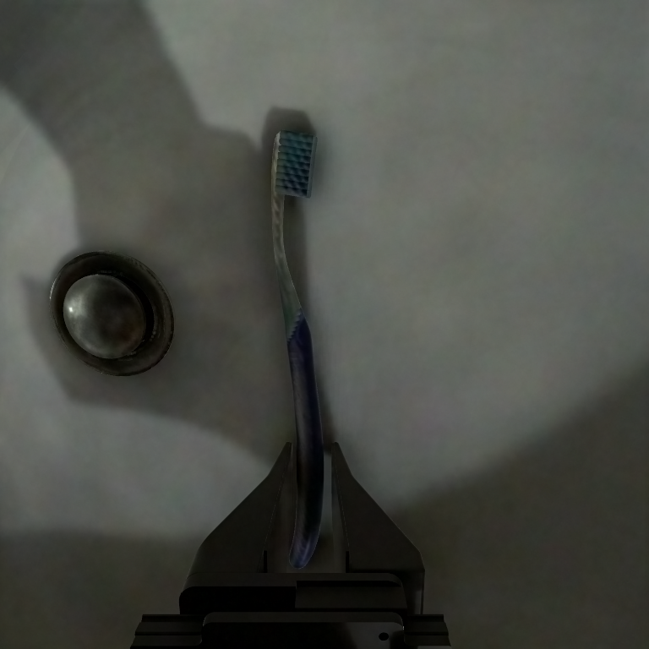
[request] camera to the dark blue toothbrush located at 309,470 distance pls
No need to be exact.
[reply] 0.21 m
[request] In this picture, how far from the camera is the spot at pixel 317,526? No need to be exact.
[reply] 0.22 m
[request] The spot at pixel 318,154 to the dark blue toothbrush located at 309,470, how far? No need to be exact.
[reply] 0.13 m
